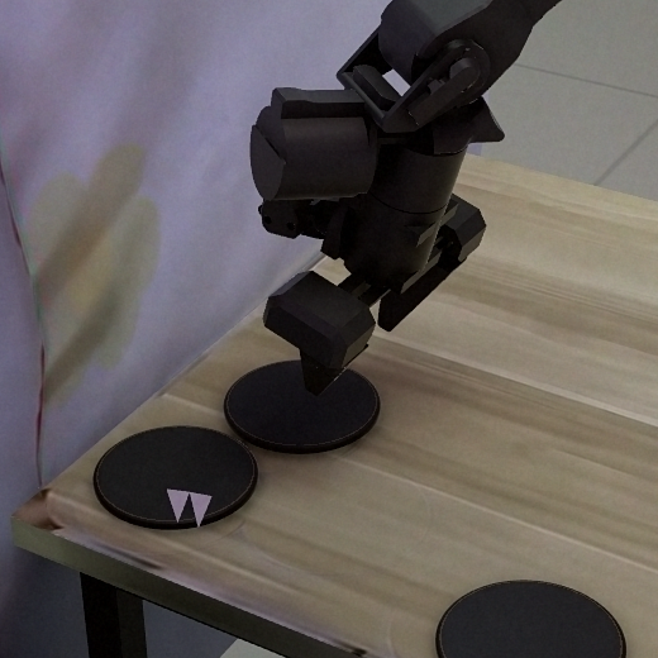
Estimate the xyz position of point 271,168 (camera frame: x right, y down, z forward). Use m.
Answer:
(-0.035, -0.096, 1.153)

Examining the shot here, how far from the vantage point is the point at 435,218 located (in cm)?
121.0

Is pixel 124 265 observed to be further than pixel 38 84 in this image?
Yes

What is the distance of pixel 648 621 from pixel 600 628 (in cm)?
3.4

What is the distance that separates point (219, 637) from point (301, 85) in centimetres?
47.5

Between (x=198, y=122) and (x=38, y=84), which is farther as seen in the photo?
(x=198, y=122)

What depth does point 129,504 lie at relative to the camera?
4.098ft

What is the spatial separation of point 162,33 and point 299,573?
366mm

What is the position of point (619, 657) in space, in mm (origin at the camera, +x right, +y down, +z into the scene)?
(169, 192, 1124)

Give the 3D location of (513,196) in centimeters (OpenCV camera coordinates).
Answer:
(15.3, -11.0, 160.6)

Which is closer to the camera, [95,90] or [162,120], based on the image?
[95,90]

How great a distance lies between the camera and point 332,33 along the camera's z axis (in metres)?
1.467

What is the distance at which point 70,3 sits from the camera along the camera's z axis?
1.162 m

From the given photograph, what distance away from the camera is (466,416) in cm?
134.0

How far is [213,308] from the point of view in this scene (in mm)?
1408

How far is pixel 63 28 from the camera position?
1.163m

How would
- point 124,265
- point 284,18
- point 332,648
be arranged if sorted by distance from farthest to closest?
point 284,18 > point 124,265 > point 332,648

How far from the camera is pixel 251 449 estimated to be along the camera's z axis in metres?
1.310

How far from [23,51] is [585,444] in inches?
18.32

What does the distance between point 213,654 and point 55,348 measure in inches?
18.48

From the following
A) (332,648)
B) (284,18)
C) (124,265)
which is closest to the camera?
(332,648)

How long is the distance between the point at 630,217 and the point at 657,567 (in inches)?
17.57

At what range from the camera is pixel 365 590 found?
1.185 meters
